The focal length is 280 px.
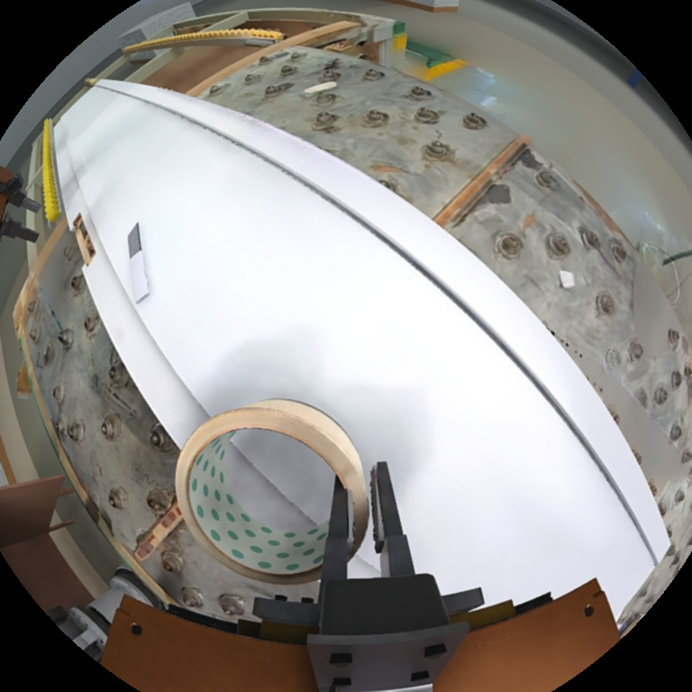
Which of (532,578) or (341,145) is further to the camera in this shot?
(341,145)

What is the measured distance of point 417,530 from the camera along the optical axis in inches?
6.92

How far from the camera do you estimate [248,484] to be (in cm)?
19.5

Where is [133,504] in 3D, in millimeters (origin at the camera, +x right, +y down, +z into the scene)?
(-269, 200, 237)

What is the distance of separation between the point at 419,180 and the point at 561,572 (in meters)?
0.47

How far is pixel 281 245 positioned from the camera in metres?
0.21

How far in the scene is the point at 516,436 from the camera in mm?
183

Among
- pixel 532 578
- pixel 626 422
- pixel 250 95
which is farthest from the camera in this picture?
pixel 250 95

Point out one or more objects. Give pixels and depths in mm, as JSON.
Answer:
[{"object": "flat rectangular strip", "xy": [141, 293], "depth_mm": 212}, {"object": "beige masking tape roll", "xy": [197, 475], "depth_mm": 113}]

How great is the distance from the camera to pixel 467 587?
0.534ft

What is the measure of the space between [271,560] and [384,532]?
0.07 m

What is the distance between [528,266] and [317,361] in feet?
0.84

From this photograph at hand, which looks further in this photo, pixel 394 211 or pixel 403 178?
pixel 403 178

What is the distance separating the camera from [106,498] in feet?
0.78

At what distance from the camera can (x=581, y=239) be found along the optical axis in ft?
0.85

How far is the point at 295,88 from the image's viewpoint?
32.3 centimetres

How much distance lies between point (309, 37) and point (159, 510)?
98.0 cm

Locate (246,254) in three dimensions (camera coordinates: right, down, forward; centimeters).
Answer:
(-8.4, -7.7, 21.5)
